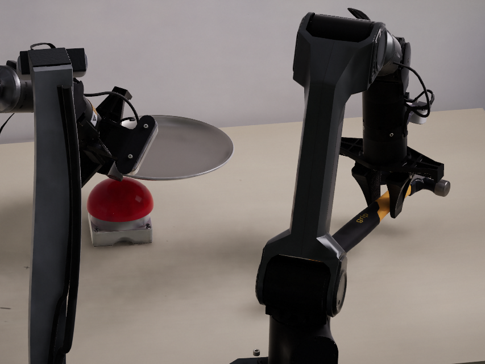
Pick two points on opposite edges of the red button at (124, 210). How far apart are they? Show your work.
Actual size: about 8.7 cm
Endpoints: (88, 213), (152, 208)
Size in pixels = sqrt((152 - 88)^2 + (213 - 208)^2) = 64 px
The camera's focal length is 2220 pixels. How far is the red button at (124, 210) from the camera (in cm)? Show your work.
Depth = focal length * actual size / size in pixels = 2220 * 8.7 / 64 = 301.8 cm
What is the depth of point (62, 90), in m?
2.327
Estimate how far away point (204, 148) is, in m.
3.009
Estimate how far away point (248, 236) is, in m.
3.008
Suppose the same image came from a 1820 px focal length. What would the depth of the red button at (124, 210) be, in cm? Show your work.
Depth = focal length * actual size / size in pixels = 1820 * 8.7 / 64 = 247.4 cm
